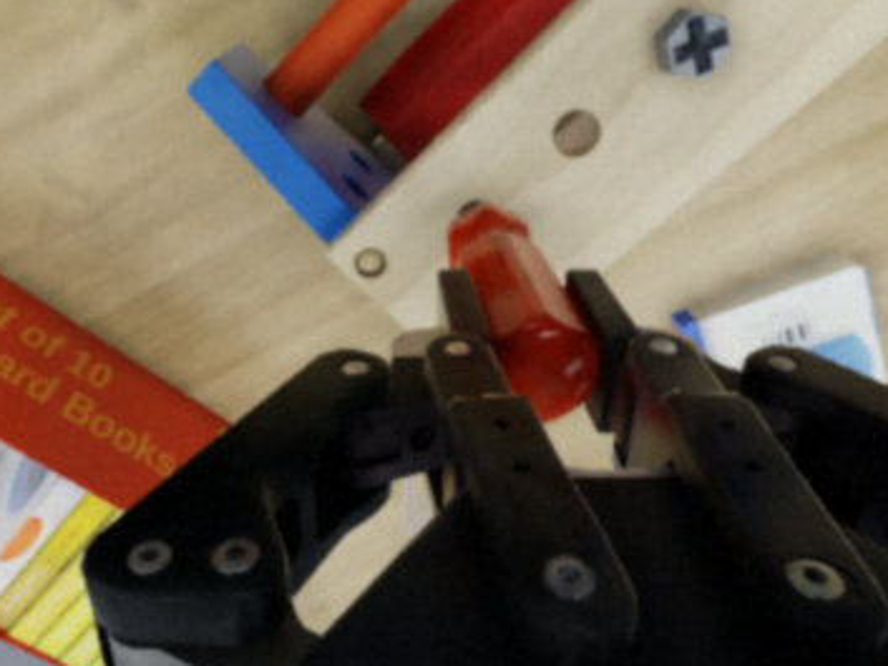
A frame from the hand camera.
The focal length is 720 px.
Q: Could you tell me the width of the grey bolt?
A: approx. 2.1cm
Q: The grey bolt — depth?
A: approx. 19.9cm
